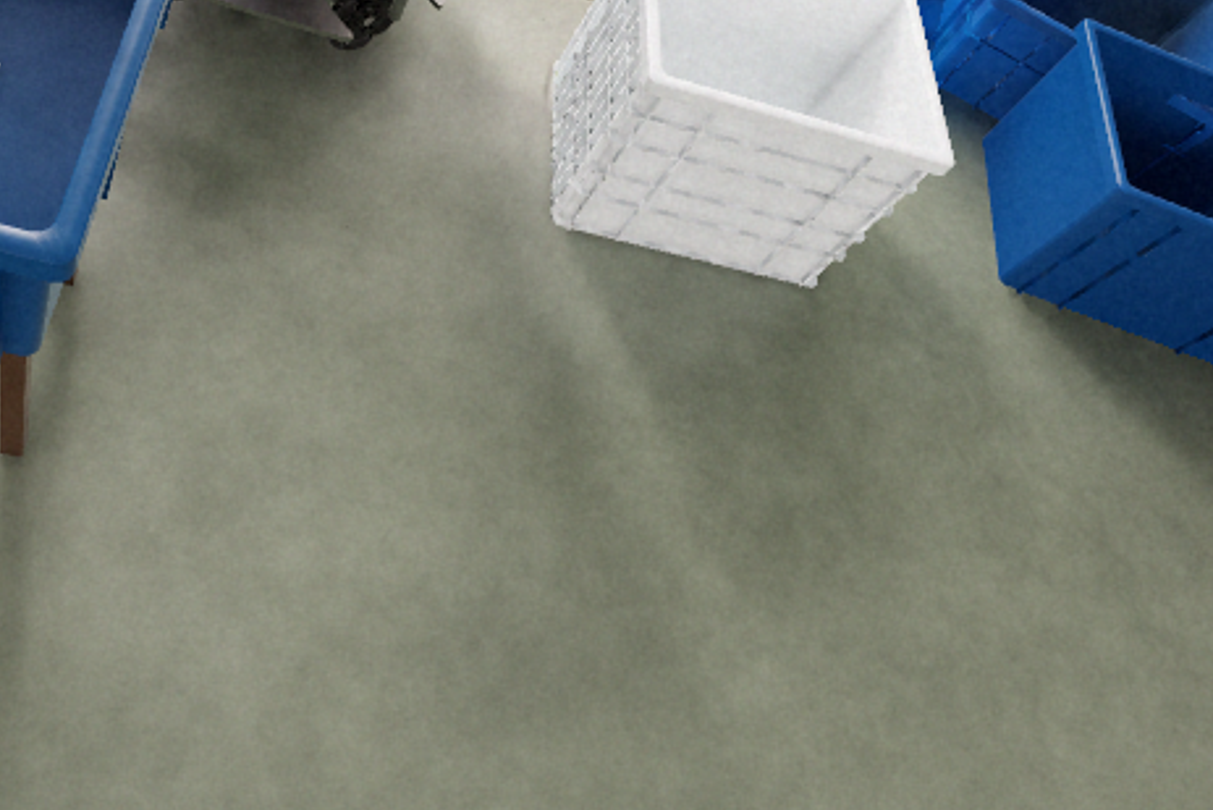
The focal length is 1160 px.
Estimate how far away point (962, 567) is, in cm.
165.5
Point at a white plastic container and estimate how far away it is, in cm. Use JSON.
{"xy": [677, 106], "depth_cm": 155.7}
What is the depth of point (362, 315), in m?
1.580
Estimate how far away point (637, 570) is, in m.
1.496
